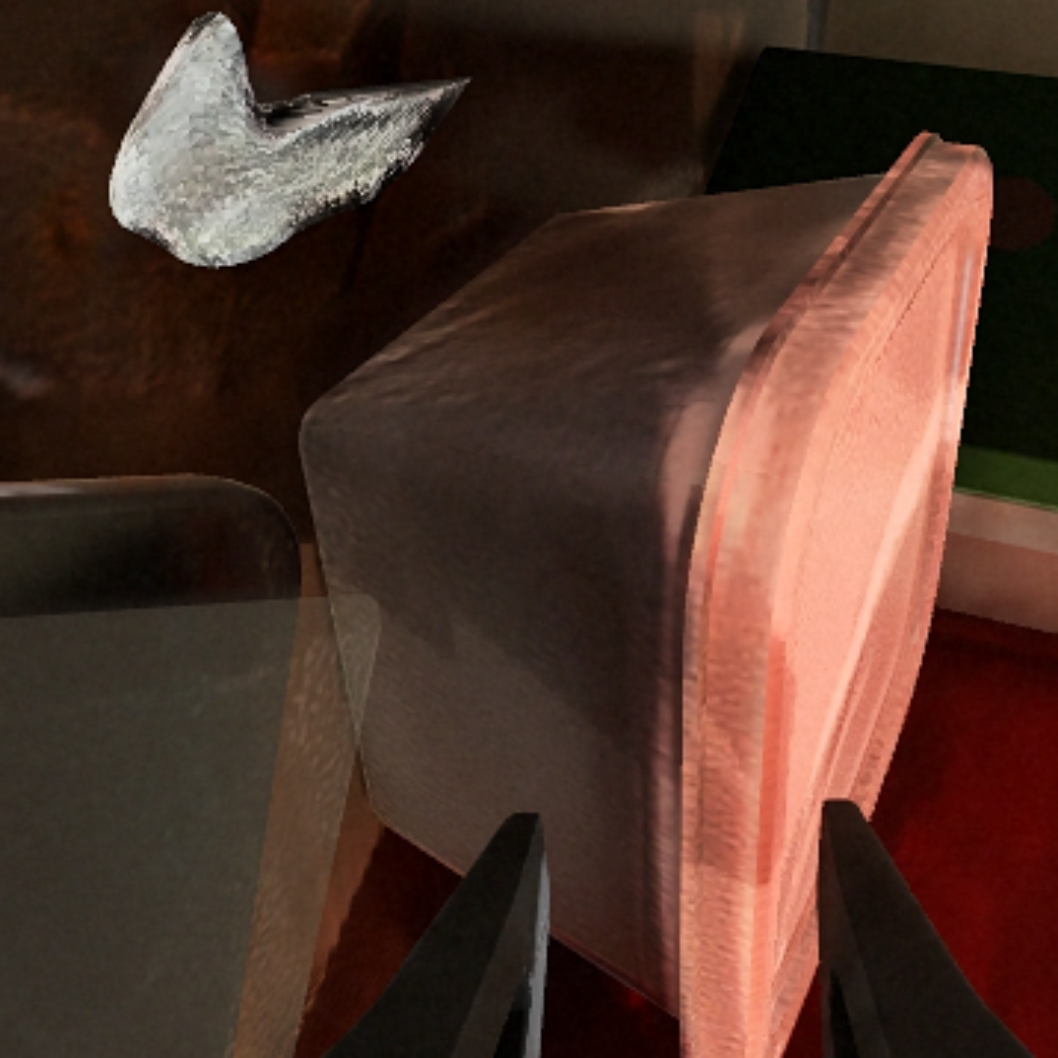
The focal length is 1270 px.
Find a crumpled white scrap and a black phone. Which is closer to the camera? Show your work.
Crumpled white scrap: at (217, 155), depth ~ 11.9 cm
Black phone: at (78, 527), depth ~ 8.0 cm
Comparison: 8.0 < 11.9
Closer to the camera: black phone
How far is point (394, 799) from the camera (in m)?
0.174
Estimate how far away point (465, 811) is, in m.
0.164
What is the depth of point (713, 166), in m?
0.267
